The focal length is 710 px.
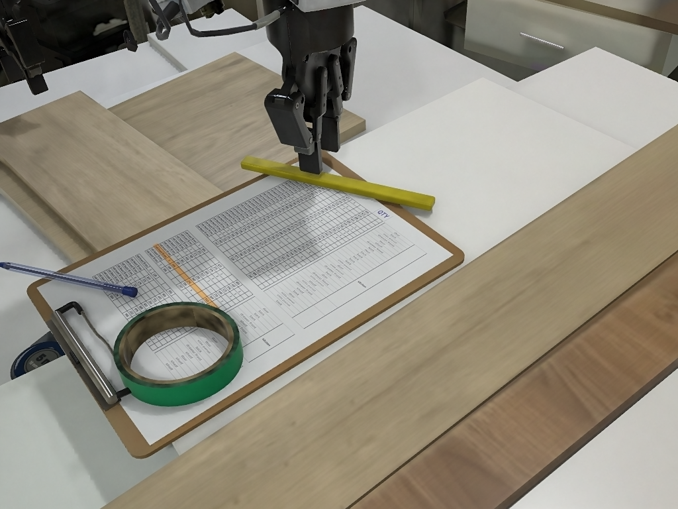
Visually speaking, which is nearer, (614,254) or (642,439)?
(642,439)

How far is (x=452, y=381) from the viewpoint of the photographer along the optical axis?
0.511 m

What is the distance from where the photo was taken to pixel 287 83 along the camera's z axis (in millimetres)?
598

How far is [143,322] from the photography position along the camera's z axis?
559 mm

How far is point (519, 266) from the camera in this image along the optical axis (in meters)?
0.596

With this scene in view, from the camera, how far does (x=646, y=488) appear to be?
44.7 centimetres

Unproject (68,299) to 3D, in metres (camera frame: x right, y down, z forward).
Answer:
(-0.231, 0.038, 0.610)

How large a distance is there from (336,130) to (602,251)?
0.881ft

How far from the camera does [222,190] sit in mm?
938

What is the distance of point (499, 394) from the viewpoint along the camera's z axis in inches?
19.72

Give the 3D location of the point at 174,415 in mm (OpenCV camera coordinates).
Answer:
(-119, 117, 516)

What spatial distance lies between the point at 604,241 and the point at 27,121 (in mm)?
838

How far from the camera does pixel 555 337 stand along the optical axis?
0.537 meters

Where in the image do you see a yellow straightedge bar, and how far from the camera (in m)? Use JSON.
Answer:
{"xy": [369, 191], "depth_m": 0.689}

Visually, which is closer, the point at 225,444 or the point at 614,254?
the point at 225,444

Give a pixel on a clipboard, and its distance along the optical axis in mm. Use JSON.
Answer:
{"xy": [340, 262], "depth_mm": 629}

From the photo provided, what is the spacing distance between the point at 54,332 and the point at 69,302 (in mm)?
35

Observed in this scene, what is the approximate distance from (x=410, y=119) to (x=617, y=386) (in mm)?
408

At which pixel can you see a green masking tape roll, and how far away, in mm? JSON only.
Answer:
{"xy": [126, 346], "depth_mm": 544}

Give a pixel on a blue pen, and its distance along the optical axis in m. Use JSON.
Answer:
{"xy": [20, 267], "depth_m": 0.632}

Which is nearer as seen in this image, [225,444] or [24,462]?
[225,444]
